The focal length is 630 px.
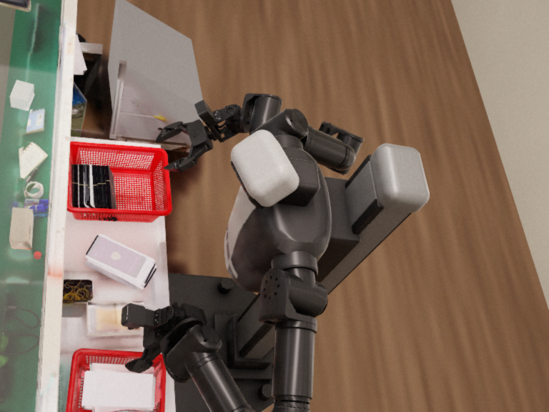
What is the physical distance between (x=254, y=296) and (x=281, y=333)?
1.173 meters

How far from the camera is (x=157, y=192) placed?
6.578 ft

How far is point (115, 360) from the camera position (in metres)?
1.682

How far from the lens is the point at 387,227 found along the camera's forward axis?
147.0cm

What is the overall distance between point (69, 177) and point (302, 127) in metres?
0.743

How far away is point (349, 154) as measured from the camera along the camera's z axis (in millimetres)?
1763

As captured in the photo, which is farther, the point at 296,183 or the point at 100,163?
the point at 100,163

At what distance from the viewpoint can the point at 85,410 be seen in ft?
5.341

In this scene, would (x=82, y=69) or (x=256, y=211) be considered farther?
(x=82, y=69)

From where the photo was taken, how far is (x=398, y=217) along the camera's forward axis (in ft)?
4.701

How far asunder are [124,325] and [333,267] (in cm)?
53.6

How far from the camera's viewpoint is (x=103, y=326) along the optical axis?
67.72 inches

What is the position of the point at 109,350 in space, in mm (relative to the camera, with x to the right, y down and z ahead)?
(-437, 382, 1653)

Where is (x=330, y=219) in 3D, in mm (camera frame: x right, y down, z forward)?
(131, 31, 1461)

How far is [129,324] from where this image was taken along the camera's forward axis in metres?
1.405

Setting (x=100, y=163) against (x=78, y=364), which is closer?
(x=78, y=364)

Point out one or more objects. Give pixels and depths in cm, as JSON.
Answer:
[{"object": "red basket", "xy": [161, 155], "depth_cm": 201.9}, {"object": "black tray", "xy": [66, 290], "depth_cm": 175.7}]

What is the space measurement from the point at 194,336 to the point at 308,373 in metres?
0.258
